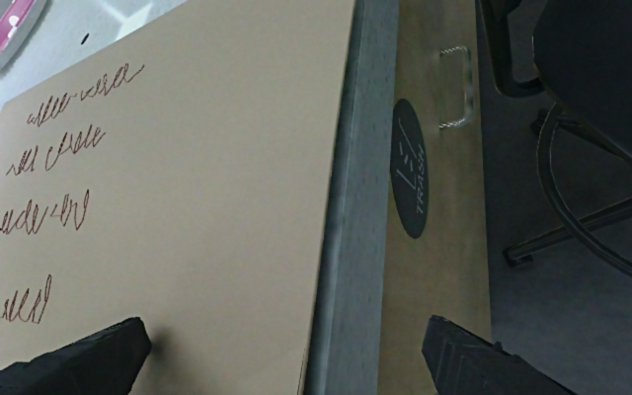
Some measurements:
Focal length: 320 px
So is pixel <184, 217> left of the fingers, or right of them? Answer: left
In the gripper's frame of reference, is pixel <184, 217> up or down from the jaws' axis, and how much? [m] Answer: 0.019 up
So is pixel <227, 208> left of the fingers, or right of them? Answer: left
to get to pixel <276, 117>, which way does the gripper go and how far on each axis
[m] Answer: 0.003 left / 0.047 up / 0.031 forward
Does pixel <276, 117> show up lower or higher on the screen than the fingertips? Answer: higher
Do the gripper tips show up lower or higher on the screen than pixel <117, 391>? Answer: higher
